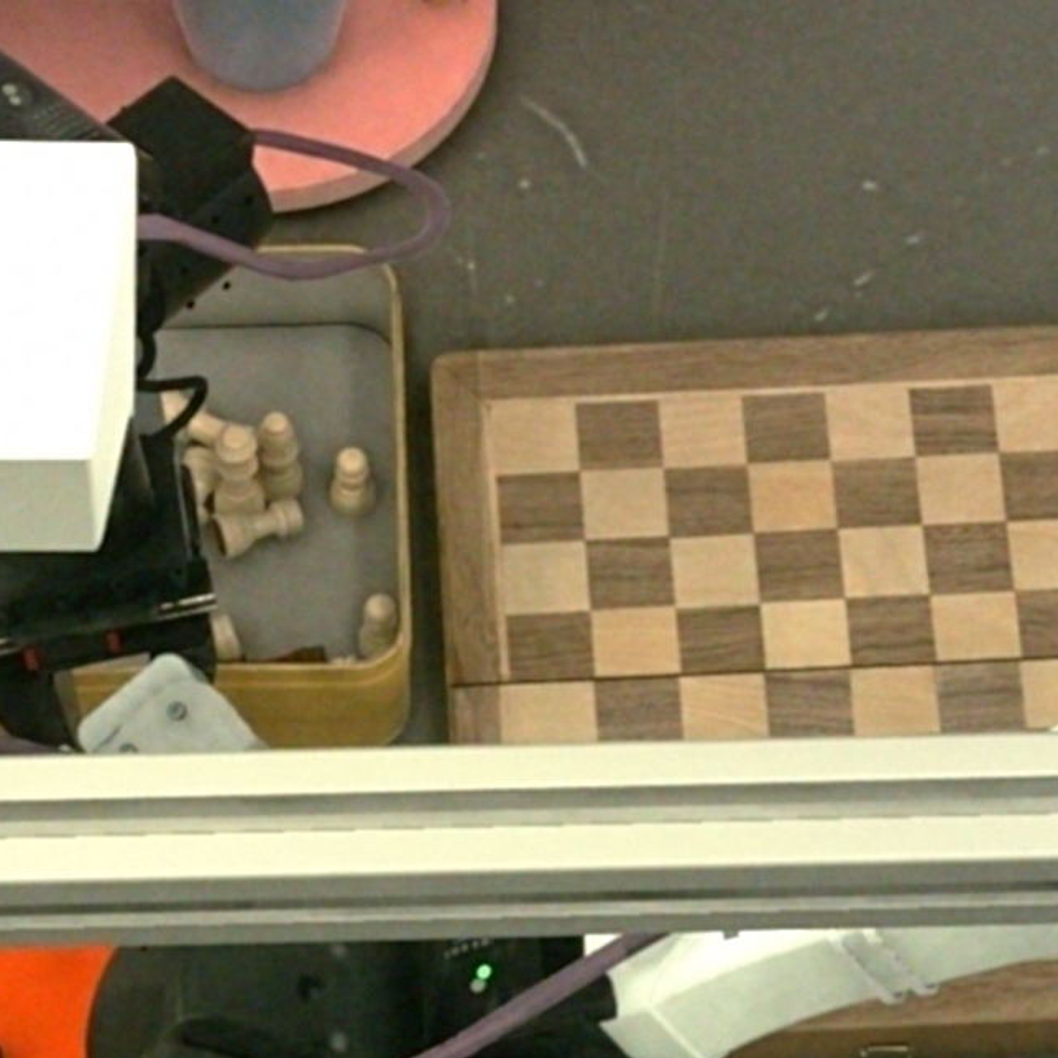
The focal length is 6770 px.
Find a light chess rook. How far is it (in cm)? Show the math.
Location: (237, 541)
Endpoints: (215, 538), (300, 509)
Size in pixels = √((300 - 215)² + (538 - 509)²) = 90 px
True size ≈ 3.3 cm
Distance from the camera = focal length · true size / size in pixels = 6770 · 3.3 / 90 = 248.2 cm
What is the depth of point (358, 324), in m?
2.53
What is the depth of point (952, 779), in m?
1.37
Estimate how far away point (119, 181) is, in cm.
135.4
